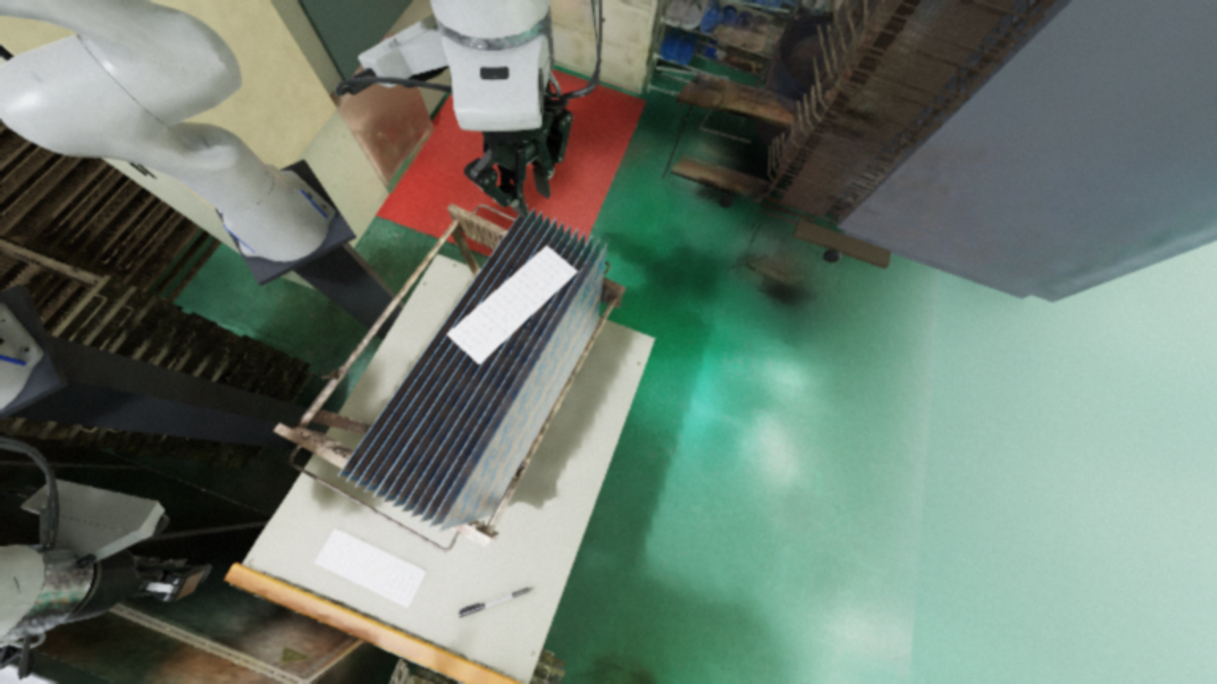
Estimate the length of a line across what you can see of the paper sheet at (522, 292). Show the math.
Actual size ≈ 21.4 cm
Opposite edges: (462, 349), (560, 257)
Size in the image = √((560 - 462)² + (349 - 257)²) = 134 px
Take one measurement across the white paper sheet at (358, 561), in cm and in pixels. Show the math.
Actual size ≈ 20.9 cm
Opposite edges: (325, 545), (416, 589)
Size in the image = √((416 - 325)² + (589 - 545)²) = 101 px
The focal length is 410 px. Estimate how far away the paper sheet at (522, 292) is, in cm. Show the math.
Distance = focal length × actual size / size in the image = 410 × 21.4 / 134 = 65.5 cm
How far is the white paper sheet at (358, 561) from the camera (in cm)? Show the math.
Distance = focal length × actual size / size in the image = 410 × 20.9 / 101 = 84.8 cm
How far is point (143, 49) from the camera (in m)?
0.491
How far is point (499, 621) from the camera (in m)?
0.828
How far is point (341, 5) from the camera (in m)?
1.493
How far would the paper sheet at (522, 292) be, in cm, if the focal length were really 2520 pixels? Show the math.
Distance = focal length × actual size / size in the image = 2520 × 21.4 / 134 = 402.4 cm
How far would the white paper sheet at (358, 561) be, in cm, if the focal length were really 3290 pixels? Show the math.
Distance = focal length × actual size / size in the image = 3290 × 20.9 / 101 = 680.8 cm
